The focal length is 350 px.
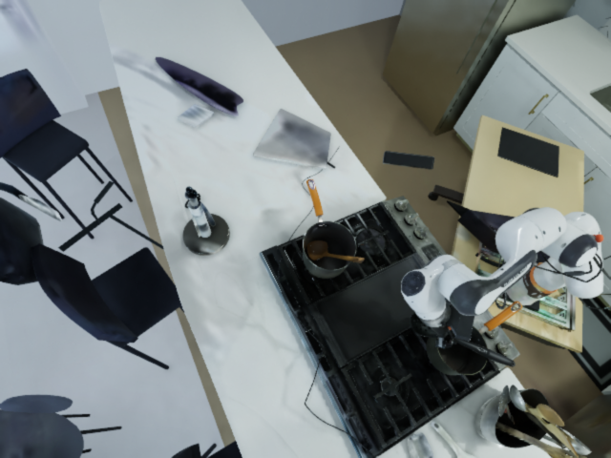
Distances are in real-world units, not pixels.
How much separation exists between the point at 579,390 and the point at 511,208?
1.272 m

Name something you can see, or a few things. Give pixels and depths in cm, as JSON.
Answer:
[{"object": "stove grate", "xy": [384, 445], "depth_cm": 105.8}, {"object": "bar stool", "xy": [56, 161], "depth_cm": 177.0}, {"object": "grey slab", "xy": [281, 146], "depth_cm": 159.0}]

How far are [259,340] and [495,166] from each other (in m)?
1.570

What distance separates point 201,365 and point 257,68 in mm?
1679

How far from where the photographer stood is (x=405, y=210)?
4.963 feet

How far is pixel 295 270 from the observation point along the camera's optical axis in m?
1.323

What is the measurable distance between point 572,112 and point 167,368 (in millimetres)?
2734

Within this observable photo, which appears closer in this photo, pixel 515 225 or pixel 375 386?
pixel 515 225

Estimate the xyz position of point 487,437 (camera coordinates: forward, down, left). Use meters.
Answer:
(1.065, 0.639, -0.557)

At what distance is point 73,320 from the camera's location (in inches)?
44.31

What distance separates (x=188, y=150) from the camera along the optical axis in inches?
61.34

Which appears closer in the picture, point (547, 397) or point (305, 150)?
point (305, 150)

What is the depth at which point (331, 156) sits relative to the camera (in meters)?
1.605

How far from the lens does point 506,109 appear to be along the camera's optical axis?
7.775ft

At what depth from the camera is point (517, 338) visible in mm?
2214

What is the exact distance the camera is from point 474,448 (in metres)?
1.107

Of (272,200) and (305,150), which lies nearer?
(272,200)

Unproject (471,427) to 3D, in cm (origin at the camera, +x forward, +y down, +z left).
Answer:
(113.4, 64.9, -54.0)
